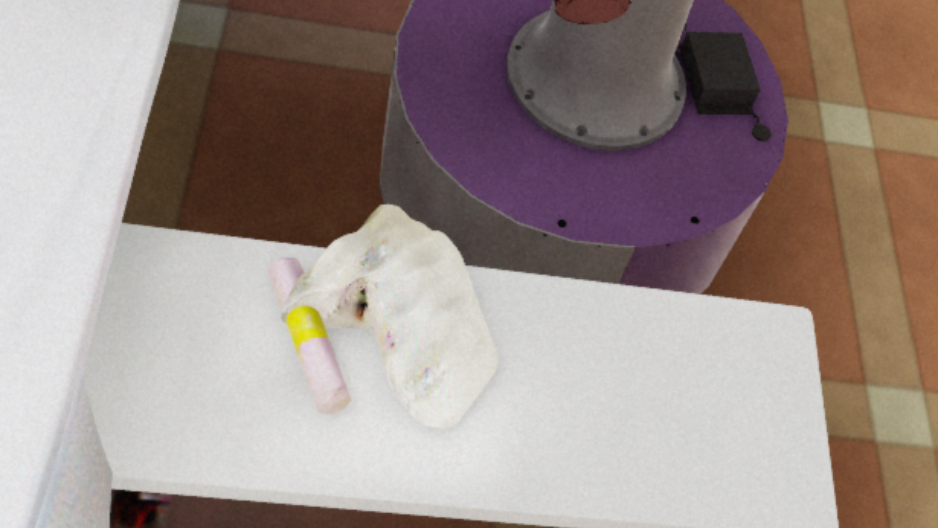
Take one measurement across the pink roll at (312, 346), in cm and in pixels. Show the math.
True size ≈ 10.3 cm
Edge pixels: (298, 306), (337, 412)
Apparent size = √((337 − 298)² + (412 − 306)²) = 113 px
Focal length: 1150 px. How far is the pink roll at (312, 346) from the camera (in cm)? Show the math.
Depth = focal length × true size ÷ apparent size = 1150 × 10.3 ÷ 113 = 104.8 cm
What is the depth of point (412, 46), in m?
1.560
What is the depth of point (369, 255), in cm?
107.4
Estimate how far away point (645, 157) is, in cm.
153.7
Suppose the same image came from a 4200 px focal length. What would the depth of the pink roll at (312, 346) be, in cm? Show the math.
Depth = focal length × true size ÷ apparent size = 4200 × 10.3 ÷ 113 = 382.8 cm
